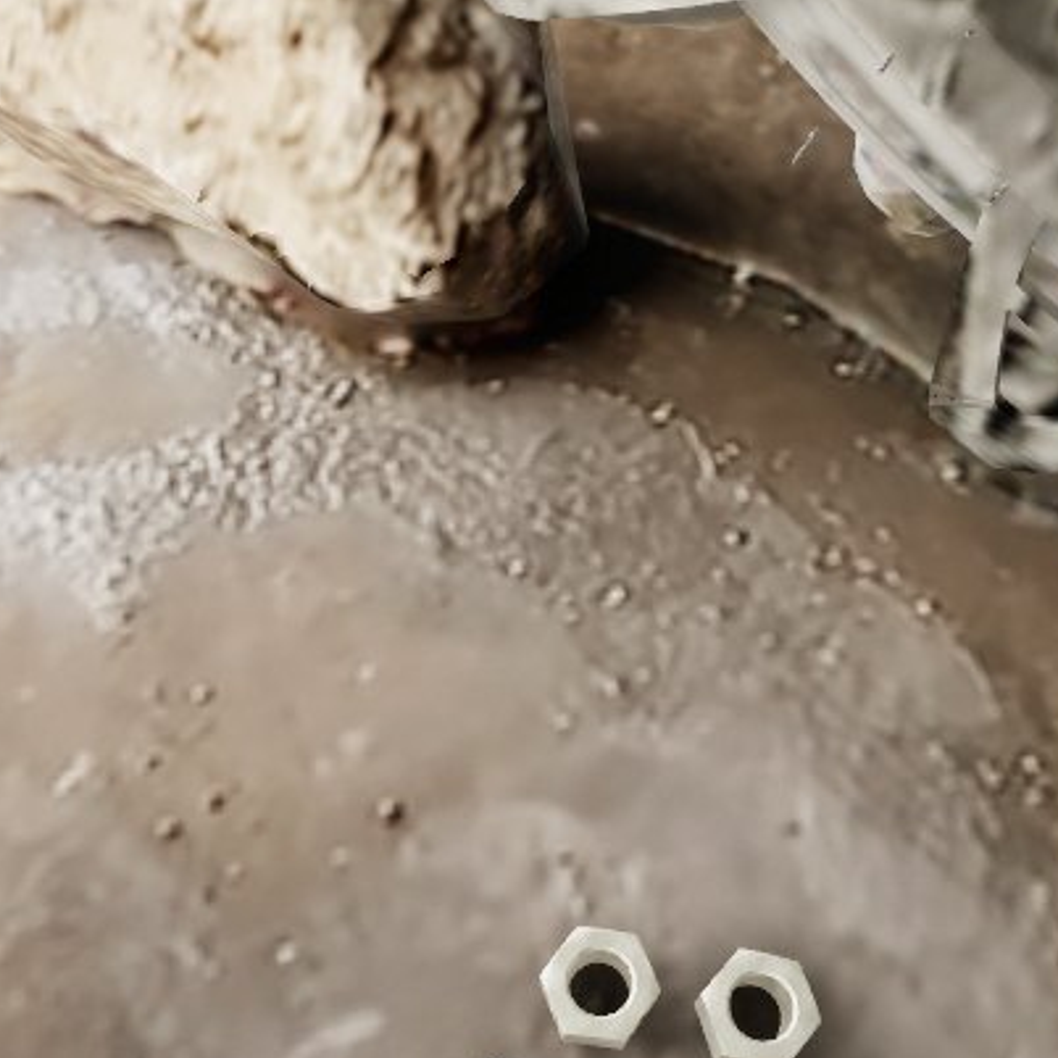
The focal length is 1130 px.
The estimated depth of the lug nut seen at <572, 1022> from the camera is 20.6 cm.
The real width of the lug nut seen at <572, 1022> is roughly 2.0 cm.
